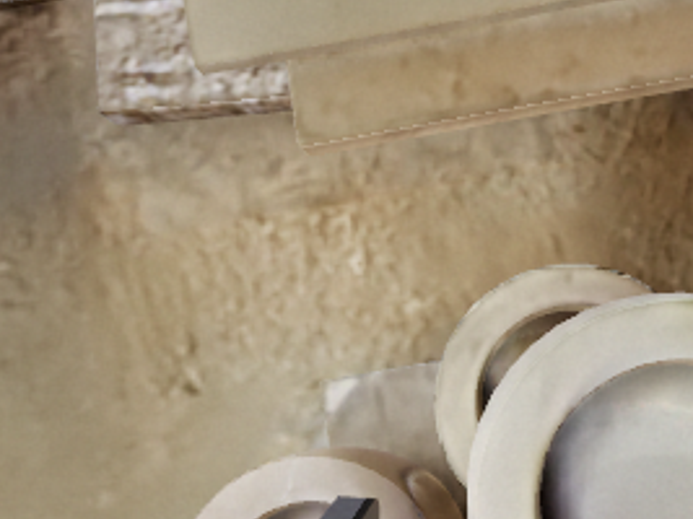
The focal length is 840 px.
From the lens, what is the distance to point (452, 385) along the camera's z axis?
379 mm

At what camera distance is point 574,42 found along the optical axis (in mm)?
351

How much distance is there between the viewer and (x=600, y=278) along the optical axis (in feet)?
1.211

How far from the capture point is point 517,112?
0.357 meters

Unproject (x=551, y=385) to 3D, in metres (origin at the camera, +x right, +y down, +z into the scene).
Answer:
(0.060, 0.037, 0.241)

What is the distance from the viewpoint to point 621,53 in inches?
13.60

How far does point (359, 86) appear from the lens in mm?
370

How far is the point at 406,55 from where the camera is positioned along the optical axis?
0.367 meters

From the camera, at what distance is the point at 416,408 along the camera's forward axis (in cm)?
51.5

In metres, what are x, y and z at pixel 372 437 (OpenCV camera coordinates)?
(0.017, 0.109, 0.518)

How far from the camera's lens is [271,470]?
15.41 inches

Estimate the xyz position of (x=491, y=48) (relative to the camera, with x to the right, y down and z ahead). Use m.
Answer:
(0.062, -0.089, 0.359)
